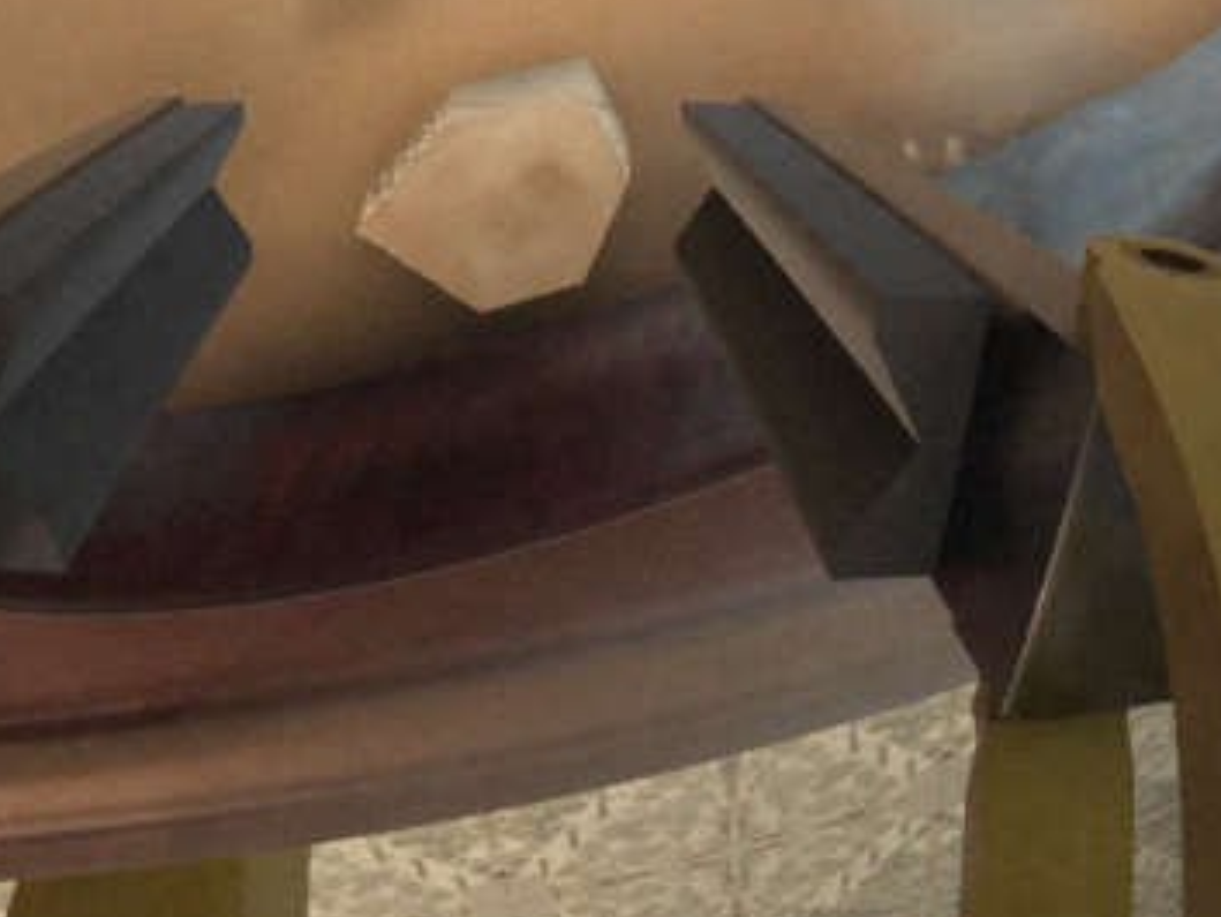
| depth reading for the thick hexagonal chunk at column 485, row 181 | 14 cm |
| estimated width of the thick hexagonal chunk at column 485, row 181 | 3 cm |
